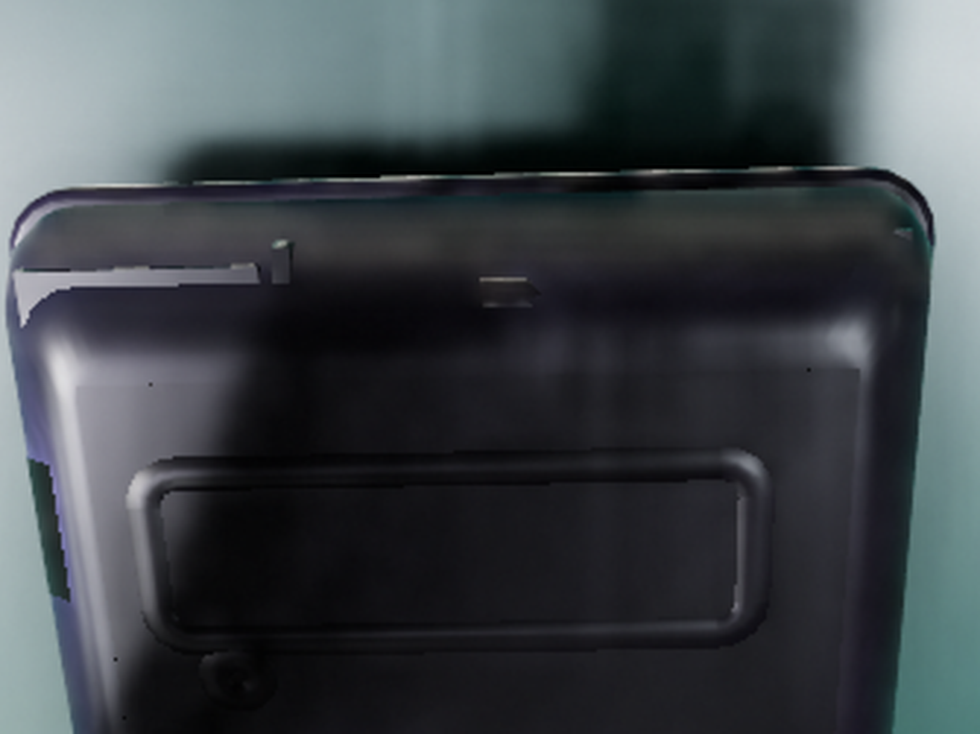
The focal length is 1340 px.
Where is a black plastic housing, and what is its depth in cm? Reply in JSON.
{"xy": [530, 545], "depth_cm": 7.9}
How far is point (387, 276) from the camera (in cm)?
7.5
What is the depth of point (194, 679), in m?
0.083
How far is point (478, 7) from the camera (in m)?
0.085
